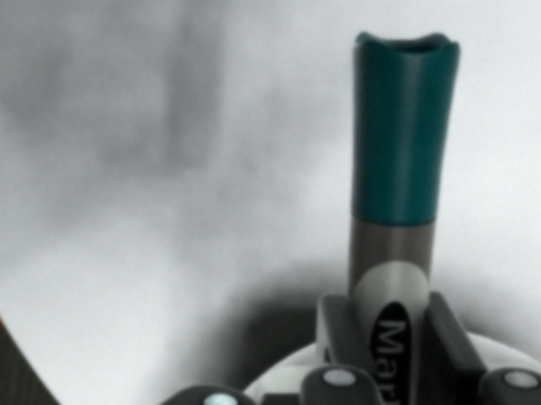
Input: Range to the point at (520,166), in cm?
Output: Depth: 29.8 centimeters.
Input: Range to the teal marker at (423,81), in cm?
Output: Depth: 14.1 centimeters.
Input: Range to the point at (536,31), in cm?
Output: Depth: 28.0 centimeters.
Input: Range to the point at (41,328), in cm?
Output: Depth: 31.2 centimeters.
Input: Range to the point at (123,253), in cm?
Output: Depth: 30.2 centimeters.
